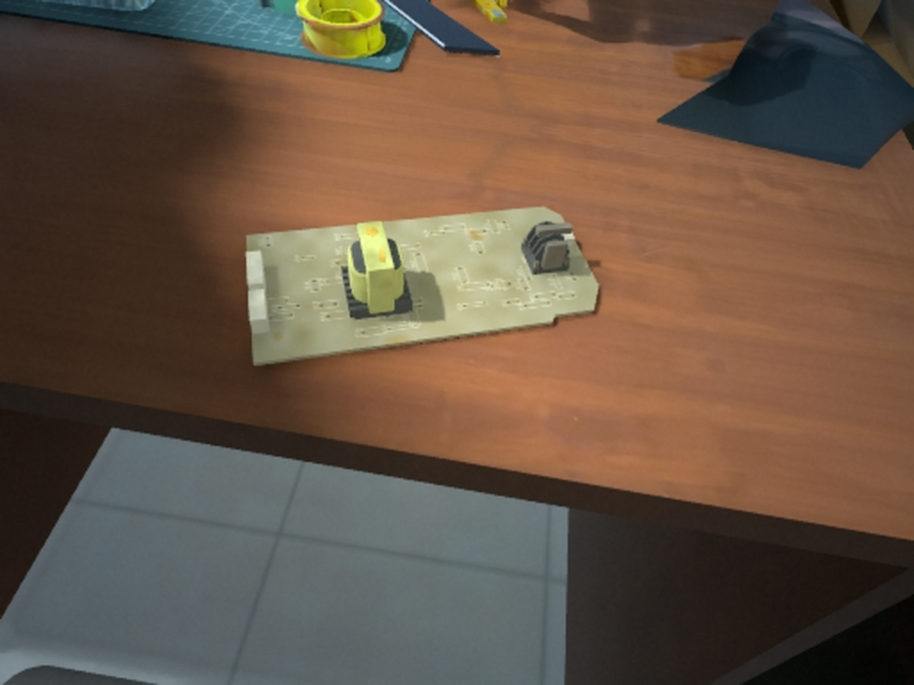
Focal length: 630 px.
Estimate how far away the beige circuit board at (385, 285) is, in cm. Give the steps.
Real span ≈ 13.2 cm
Opposite edges: (248, 300), (587, 264)
Apparent span = √((587 − 248)² + (300 − 264)²) = 341 px
Depth = focal length × real span / apparent span = 630 × 13.2 / 341 = 24.4 cm
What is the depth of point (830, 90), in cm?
34.8
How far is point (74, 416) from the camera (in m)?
0.213
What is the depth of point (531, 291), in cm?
24.4
